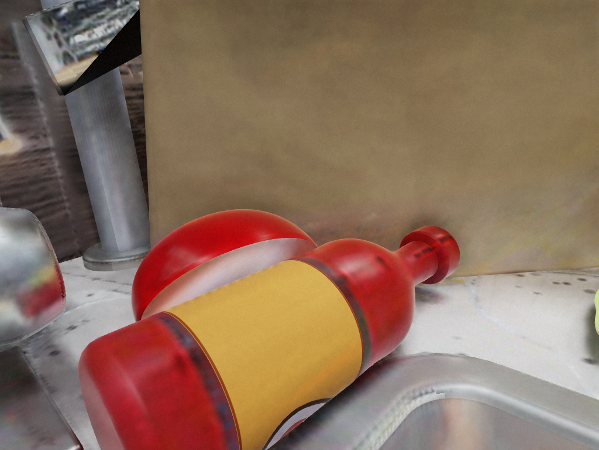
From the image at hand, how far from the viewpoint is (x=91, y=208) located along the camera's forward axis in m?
0.22

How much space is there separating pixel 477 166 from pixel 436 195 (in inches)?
0.66

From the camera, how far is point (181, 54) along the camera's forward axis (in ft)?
0.41

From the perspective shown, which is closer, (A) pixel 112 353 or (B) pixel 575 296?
(A) pixel 112 353

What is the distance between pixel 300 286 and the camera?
3.31 inches

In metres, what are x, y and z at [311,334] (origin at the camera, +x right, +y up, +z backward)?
(0.002, -0.021, -0.078)

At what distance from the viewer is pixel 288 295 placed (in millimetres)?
81

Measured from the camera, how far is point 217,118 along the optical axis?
0.436ft

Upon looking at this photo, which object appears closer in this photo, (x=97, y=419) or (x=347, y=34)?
(x=97, y=419)

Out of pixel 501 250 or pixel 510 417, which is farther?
pixel 501 250

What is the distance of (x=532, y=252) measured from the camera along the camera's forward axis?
15.0cm

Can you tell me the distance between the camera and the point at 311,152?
0.14 meters

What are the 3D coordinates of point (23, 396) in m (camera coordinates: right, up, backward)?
(-0.056, -0.035, -0.081)

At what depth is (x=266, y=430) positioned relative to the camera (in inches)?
2.75

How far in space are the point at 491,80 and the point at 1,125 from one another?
207 mm

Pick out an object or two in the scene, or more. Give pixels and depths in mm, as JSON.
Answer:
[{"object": "red ketchup bottle", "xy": [172, 377], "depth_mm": 62}]

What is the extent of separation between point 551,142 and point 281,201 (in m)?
0.10

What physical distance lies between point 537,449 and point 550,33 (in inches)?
4.65
